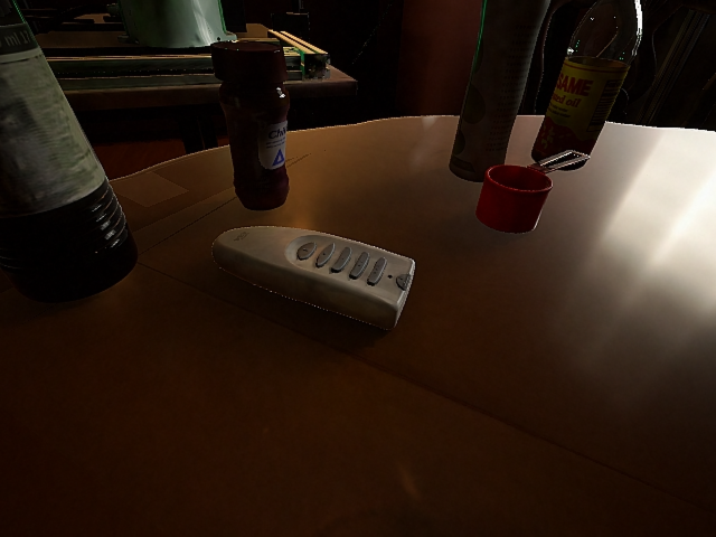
Not the pixel distance, the real one: how far is the spray bottle near (503,76) from the spot at pixel (10,219)? Use a full sentence. The straight-line distance between the spray bottle near (503,76) and the spot at pixel (10,219) is 34.2 cm.
Not the pixel distance, the real one: how far is the clear glass bottle near (585,79) from the red round container near (503,199)? Use a full sentence. The straight-line distance between the clear glass bottle near (585,79) and the red round container near (503,199) is 17.0 cm.
Not the pixel distance, the real one: how far is the white remote control near (324,263) from the small dark jar near (258,123)? Use a full sentence. The straight-line distance between the white remote control near (324,263) and the small dark jar near (258,123) is 11.8 cm.
Not the pixel distance, the real one: how far is the spot at pixel (471,180) from the spot at pixel (49,49)? Use a full sentence. The straight-line distance between the spot at pixel (471,180) and the spot at pixel (49,49) is 63.9 cm.
Not the pixel distance, the real one: how far is the spot at pixel (3,113) from the spot at pixel (75,39)? Use a full sentence. The straight-line distance between the spot at pixel (3,113) and the spot at pixel (75,39) is 63.6 cm.
